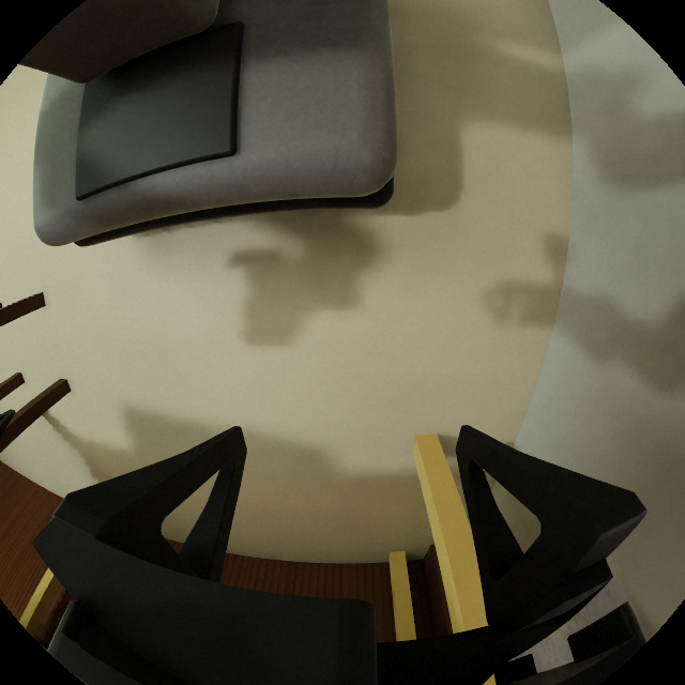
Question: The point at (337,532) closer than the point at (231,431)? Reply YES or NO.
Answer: NO

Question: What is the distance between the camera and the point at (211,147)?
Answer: about 189 mm

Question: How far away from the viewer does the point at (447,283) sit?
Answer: about 441 mm

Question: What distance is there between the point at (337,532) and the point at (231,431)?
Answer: about 765 mm

